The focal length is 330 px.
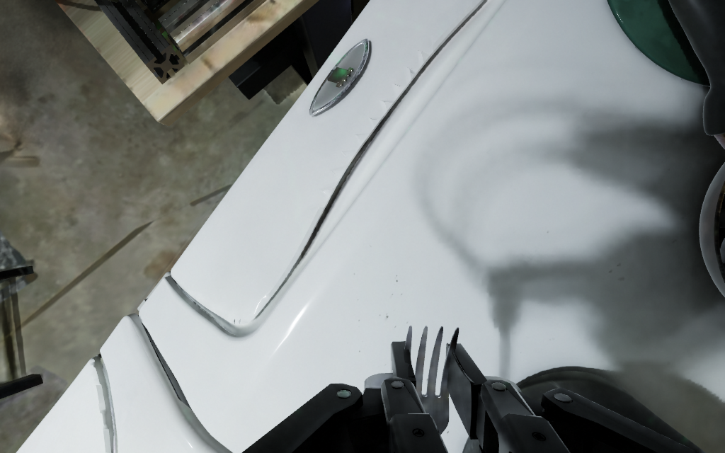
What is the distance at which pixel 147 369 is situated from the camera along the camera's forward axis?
1.079 ft

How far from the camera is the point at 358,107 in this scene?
1.080 feet

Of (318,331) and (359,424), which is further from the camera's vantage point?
(318,331)

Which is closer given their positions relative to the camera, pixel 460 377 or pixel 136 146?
pixel 460 377

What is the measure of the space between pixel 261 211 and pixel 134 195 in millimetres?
1138

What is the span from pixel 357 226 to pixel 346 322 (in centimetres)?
8.6

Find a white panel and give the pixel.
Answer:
(234, 250)

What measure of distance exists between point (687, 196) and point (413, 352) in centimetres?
27.6

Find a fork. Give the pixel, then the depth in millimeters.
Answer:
[427, 399], 157 millimeters

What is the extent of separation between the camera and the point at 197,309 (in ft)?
1.131

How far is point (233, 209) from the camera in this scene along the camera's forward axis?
14.12 inches

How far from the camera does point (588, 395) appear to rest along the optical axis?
0.827 feet

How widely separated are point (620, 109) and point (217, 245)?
403mm

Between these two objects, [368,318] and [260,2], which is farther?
[260,2]

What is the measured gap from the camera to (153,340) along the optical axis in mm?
352

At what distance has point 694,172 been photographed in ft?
0.955

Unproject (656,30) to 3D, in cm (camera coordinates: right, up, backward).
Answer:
(24.7, 16.5, -28.0)

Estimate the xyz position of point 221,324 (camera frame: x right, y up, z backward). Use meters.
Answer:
(-0.139, -0.097, -0.329)

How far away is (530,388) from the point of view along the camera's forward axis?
0.276 m
